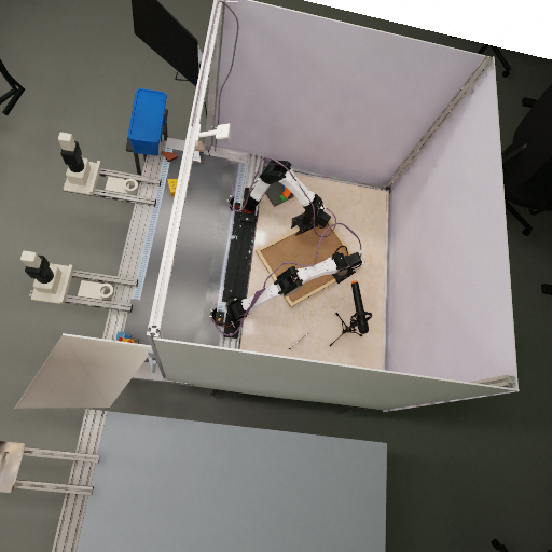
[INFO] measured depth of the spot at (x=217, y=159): 250 cm.
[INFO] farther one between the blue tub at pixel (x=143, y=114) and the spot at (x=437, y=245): The blue tub at pixel (x=143, y=114).
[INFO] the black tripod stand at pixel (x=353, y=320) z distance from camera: 207 cm.
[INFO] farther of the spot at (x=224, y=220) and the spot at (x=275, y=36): The spot at (x=224, y=220).
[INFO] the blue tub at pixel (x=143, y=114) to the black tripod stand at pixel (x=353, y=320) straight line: 146 cm.
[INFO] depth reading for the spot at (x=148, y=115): 236 cm.
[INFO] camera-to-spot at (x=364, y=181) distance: 268 cm.
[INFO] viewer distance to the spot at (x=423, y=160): 231 cm.
